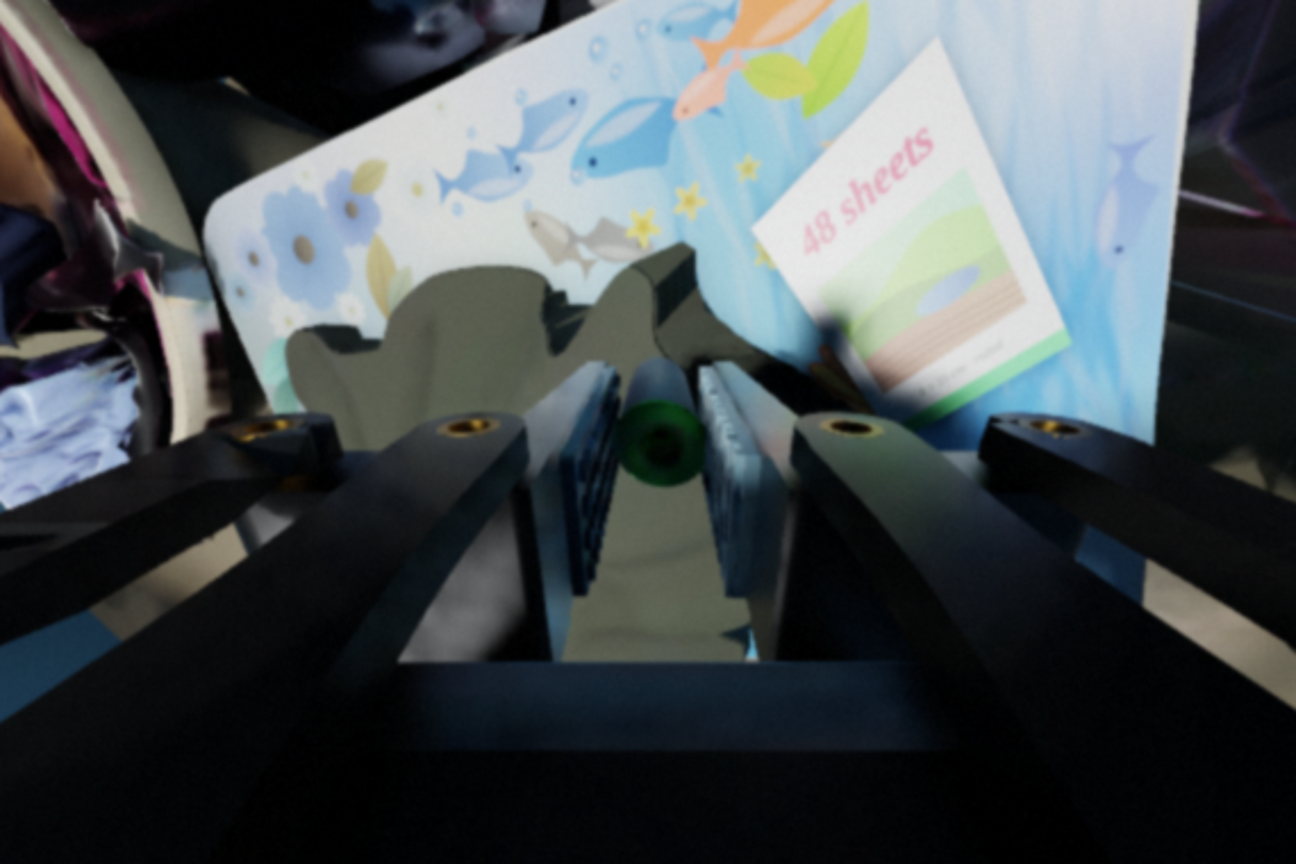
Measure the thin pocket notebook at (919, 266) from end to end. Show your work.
Physical size ≈ 14.7 cm
Edge pixels: (844, 132), (988, 389)
Apparent size = √((988 - 844)² + (389 - 132)²) = 295 px
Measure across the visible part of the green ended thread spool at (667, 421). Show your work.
Physical size ≈ 1.7 cm
Edge pixels: (618, 421), (699, 421)
Apparent size = 699 - 618 = 81 px
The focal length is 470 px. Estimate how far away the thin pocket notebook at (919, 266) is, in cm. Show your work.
Depth = focal length × physical size / apparent size = 470 × 14.7 / 295 = 23.4 cm
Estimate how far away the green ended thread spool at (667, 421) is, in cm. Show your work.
Depth = focal length × physical size / apparent size = 470 × 1.7 / 81 = 9.9 cm
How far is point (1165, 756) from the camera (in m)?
0.015
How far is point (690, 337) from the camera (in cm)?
24.0
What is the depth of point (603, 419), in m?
0.078
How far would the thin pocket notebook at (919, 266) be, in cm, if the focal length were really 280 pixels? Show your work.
Depth = focal length × physical size / apparent size = 280 × 14.7 / 295 = 14.0 cm
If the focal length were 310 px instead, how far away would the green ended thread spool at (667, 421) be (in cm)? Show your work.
Depth = focal length × physical size / apparent size = 310 × 1.7 / 81 = 6.5 cm
